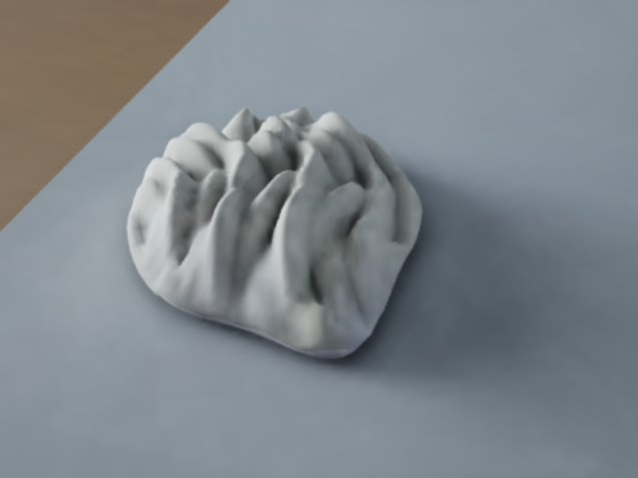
- From the camera, how far is the crumpled rag at 342,229, in meters?
- Around 0.310 metres.
- From this photo, how wide is the crumpled rag at 342,229, in meters?
- My estimate is 0.133 metres.
